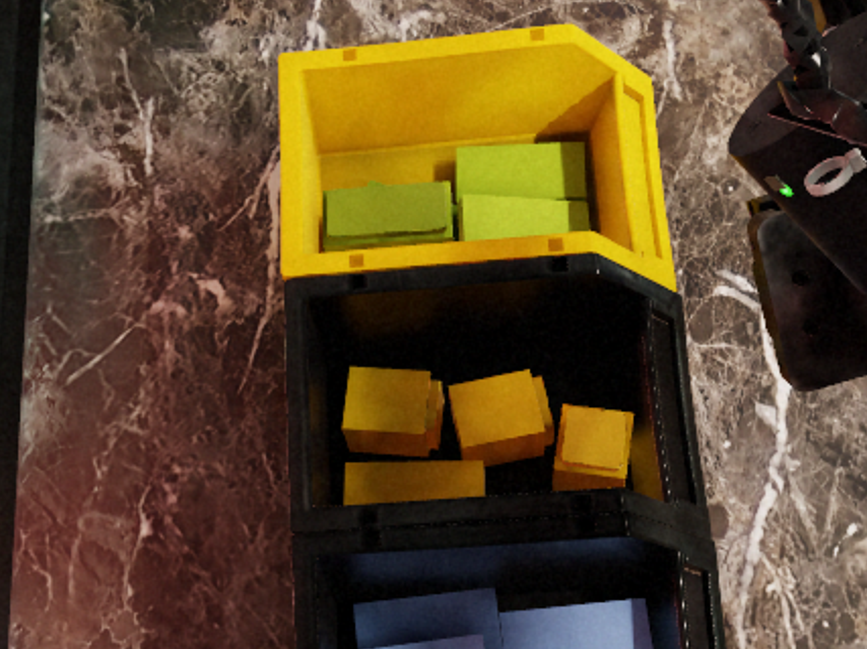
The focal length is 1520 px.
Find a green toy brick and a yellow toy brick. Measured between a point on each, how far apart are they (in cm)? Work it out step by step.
Green toy brick: pixel (561, 181), depth ≈ 74.8 cm
Yellow toy brick: pixel (396, 402), depth ≈ 70.1 cm
Offset in the image plane ≈ 13.9 cm
Depth offset = 74.8 - 70.1 = 4.7 cm
Straight-line distance = √(offset in the image plane² + depth offset²) = √(13.9² + 4.7²) = 14.7 cm
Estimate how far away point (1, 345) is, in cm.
80.2
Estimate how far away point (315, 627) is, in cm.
62.3
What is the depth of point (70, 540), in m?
0.738
